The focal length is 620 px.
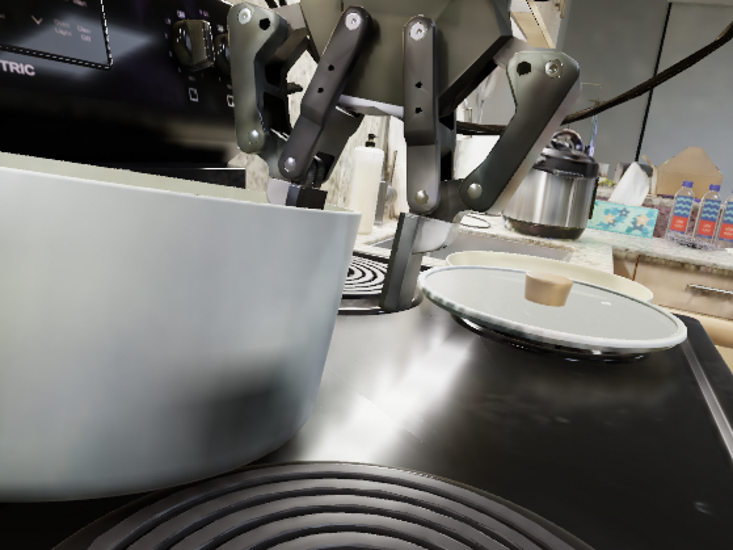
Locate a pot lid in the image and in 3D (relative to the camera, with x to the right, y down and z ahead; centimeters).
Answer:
(595, 310), at (21.5, 3.3, 57.1)

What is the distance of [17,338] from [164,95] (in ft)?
1.647

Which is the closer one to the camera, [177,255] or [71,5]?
[177,255]

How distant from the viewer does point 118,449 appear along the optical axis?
200mm

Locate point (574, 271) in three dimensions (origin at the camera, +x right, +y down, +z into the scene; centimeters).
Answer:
(33.7, -0.7, 98.8)

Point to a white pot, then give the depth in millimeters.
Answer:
[8,296], 176 millimeters

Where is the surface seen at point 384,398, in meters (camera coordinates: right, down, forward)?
(0.011, 0.074, 0.370)

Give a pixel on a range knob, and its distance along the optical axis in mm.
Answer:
(186,32), 649 mm

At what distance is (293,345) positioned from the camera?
24.1 cm

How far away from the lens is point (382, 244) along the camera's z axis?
1339mm

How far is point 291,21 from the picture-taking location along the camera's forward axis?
245 mm

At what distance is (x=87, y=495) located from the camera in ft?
0.666

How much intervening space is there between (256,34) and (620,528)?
10.11 inches

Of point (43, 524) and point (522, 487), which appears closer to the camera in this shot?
point (43, 524)

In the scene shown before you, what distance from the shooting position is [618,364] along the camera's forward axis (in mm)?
492

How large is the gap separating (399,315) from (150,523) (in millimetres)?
353

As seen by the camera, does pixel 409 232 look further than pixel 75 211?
Yes

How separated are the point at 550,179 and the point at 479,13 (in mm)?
1484

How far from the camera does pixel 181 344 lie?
201 mm

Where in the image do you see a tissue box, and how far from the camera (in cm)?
[613, 213], 204.0 cm

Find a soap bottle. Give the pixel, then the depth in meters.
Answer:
(366, 156), 1.280 meters

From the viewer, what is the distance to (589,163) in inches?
63.90
